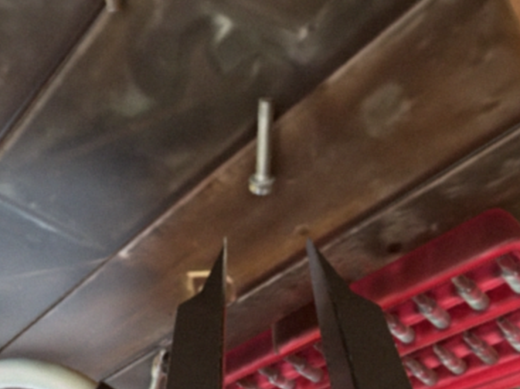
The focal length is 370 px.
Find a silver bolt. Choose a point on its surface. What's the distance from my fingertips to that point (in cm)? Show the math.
Where the fingertips would meet: at (267, 242), depth ~ 12.6 cm
Silver bolt: at (258, 186), depth ~ 17.1 cm
Ahead = object depth - fingertip depth = 17.1 - 12.6 = 4.5 cm
Right of the fingertips ~ 0.0 cm
Down from the fingertips ~ -2.1 cm
Straight-line distance = sqrt(ahead**2 + right**2 + down**2) = sqrt(4.5**2 + 0.0**2 + (-2.1)**2) = 5.0 cm
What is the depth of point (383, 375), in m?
0.078
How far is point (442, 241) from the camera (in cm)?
19.9
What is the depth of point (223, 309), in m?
0.093
